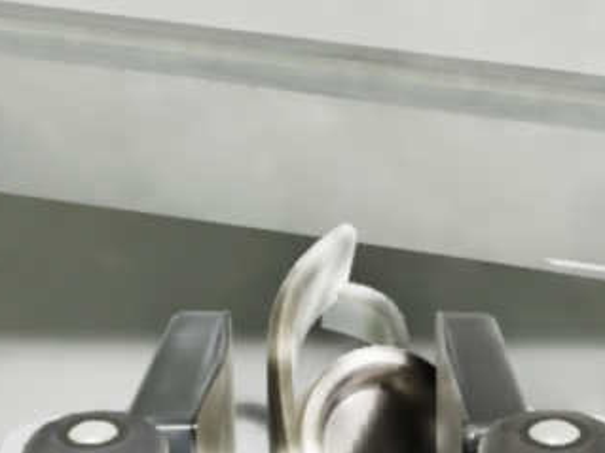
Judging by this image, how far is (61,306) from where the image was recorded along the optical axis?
19.6 centimetres

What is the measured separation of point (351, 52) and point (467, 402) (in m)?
0.069

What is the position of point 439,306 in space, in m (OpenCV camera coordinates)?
(0.021, 0.012, 0.195)

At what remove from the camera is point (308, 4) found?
171 mm

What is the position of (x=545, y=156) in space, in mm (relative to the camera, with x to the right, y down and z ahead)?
(34, -10, 182)

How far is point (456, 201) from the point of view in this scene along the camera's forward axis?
0.192 metres

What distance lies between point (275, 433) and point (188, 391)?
1.9cm

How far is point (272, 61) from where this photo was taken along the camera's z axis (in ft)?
0.593

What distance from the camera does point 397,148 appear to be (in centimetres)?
18.7

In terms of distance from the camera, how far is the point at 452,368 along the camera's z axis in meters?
0.132

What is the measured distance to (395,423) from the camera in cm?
15.0

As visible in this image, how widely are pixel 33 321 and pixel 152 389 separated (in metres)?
0.074

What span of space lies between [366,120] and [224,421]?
0.219ft

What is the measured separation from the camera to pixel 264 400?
184 millimetres

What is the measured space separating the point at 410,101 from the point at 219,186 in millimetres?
37

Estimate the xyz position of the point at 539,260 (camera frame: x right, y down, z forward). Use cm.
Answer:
(3.7, 0.5, 19.8)

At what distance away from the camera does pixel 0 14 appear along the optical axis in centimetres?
18.3

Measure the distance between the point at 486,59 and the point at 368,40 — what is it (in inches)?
0.63
